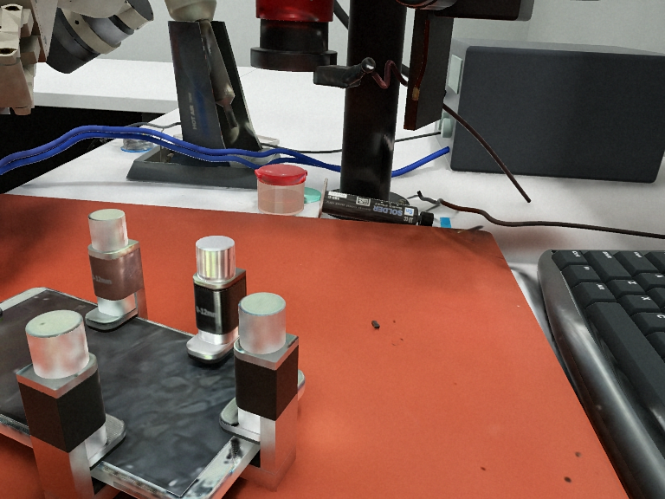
(1) Estimate the camera's range to pixel column 62, row 46. I need it in inches.
Solution: 25.9 in
(2) Estimate the camera's range to the dark cable at column 521, row 191. I need it in inches.
Solution: 19.6 in
(3) Estimate the camera's range to the black solder paste syringe at column 402, row 216. I need it in inches.
Solution: 16.8 in
(4) Estimate the camera's range to pixel column 595, row 178. I need it in inches.
Solution: 23.3 in
(5) Estimate the camera's range to pixel column 70, row 41. I need it in inches.
Solution: 25.8 in
(6) Estimate the camera's range to pixel column 225, row 398. I need it in inches.
Solution: 8.0 in
(7) Out of pixel column 610, row 35 and pixel column 70, row 389, which is closer in?
Solution: Pixel column 70, row 389
